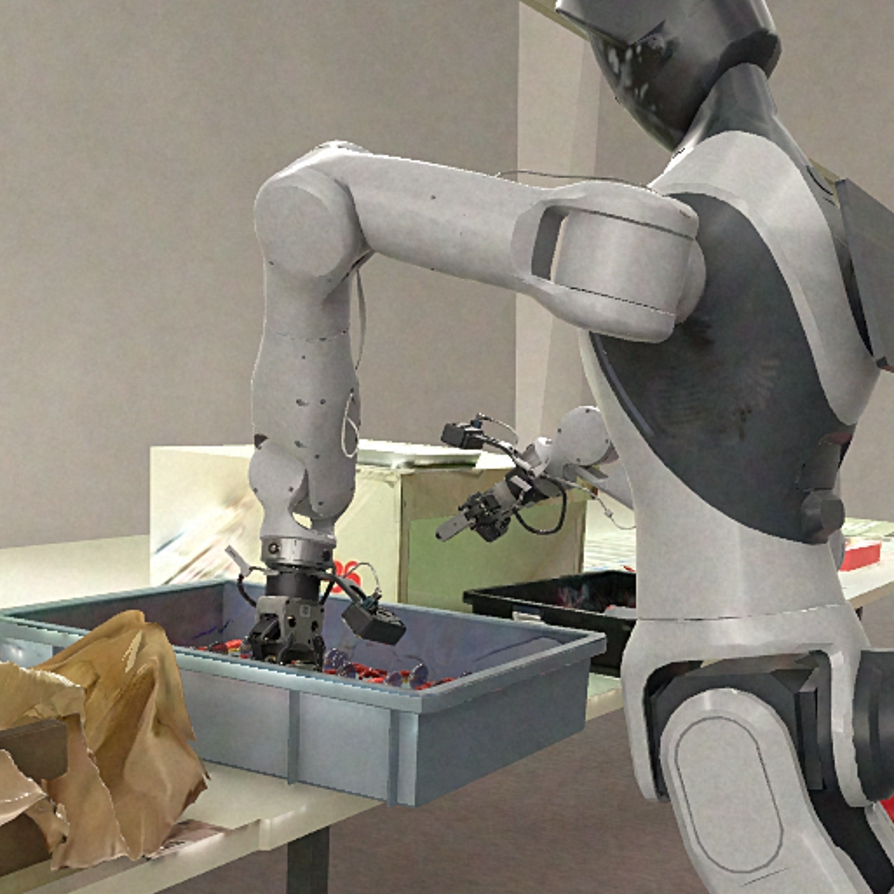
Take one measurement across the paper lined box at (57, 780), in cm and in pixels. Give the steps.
True span ≈ 16.9 cm
Endpoints: (26, 669), (83, 871)
Span in the image = sqrt((83 - 26)^2 + (871 - 669)^2) = 210 px
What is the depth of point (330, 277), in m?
1.214
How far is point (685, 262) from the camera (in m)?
1.153
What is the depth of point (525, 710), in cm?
148.0
